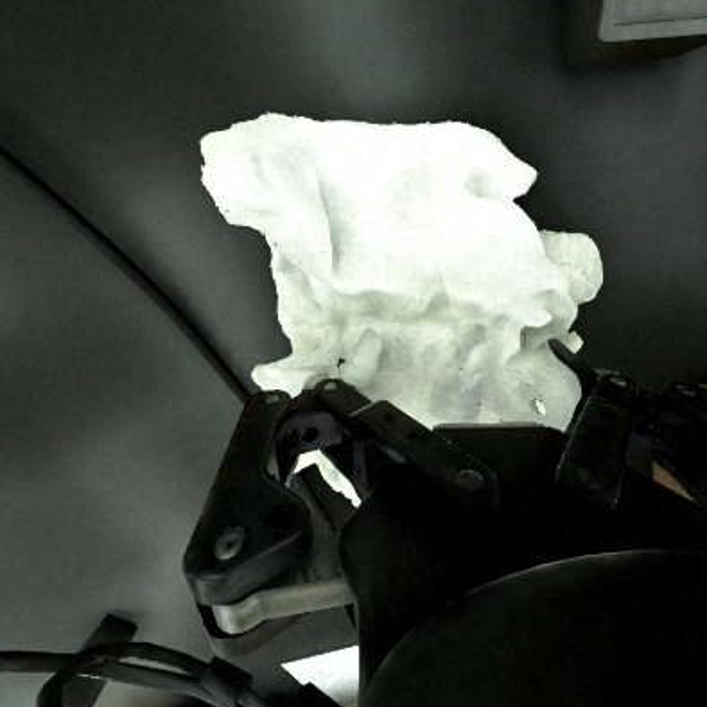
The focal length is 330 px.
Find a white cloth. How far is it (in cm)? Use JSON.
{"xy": [424, 225], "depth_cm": 13.3}
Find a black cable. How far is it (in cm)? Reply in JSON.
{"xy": [226, 375], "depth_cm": 19.1}
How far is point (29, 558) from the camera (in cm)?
25.7
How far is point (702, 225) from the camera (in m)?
0.168
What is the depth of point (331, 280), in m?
0.126
